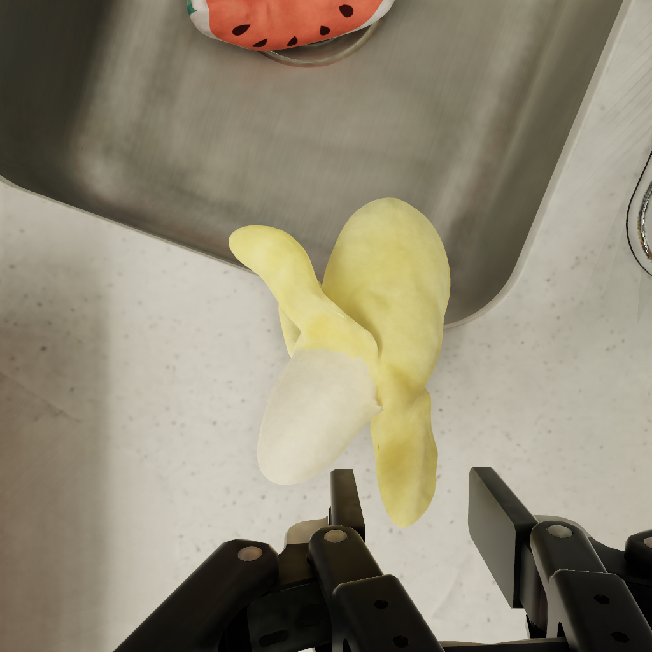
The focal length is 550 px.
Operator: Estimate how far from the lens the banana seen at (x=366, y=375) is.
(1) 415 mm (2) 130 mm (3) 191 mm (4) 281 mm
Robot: 3
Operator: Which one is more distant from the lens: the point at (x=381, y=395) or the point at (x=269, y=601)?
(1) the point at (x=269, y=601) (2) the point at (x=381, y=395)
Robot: 2
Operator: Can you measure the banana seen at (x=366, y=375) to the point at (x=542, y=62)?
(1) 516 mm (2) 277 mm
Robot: 2
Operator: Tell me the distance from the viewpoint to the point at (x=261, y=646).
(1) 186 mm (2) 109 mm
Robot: 2
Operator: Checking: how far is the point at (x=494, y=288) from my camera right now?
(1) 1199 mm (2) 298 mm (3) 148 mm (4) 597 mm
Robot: 2
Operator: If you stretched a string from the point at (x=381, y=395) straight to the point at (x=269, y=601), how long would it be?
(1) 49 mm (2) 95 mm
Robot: 2
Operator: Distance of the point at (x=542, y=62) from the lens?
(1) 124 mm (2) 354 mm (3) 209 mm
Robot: 2
